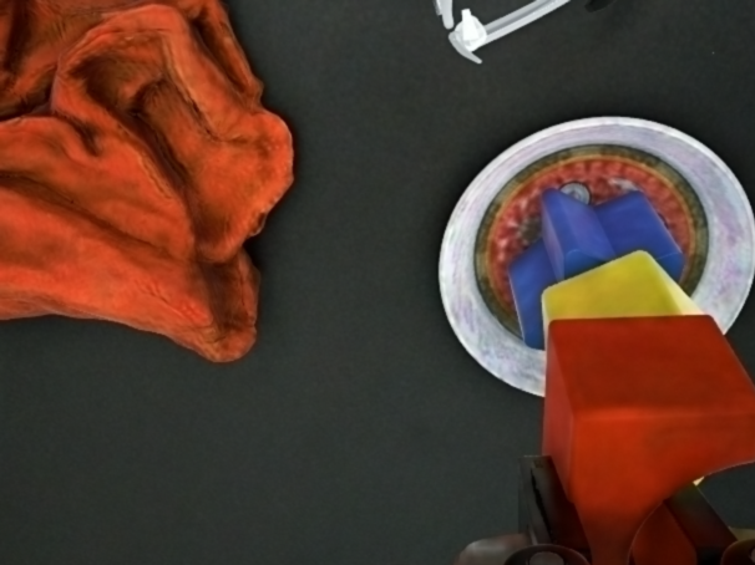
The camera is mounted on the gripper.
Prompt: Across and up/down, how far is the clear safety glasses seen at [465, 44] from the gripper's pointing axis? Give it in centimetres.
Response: Left: 2.1 cm, then up: 8.5 cm

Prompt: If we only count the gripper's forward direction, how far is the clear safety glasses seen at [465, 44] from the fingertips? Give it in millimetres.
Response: ~82 mm

